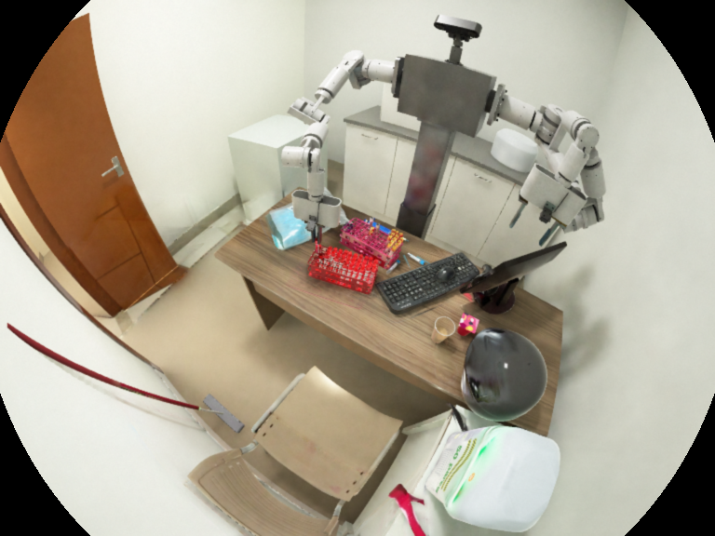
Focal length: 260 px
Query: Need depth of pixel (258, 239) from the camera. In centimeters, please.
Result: Roughly 108.7 cm
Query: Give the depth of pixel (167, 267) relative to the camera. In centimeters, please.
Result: Roughly 179.0 cm
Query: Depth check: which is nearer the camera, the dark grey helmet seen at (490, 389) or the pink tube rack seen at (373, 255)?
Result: The dark grey helmet
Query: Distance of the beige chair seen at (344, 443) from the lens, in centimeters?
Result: Roughly 88.7 cm
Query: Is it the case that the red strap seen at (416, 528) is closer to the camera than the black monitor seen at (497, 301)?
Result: Yep
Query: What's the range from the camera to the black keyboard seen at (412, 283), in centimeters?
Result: Roughly 96.5 cm
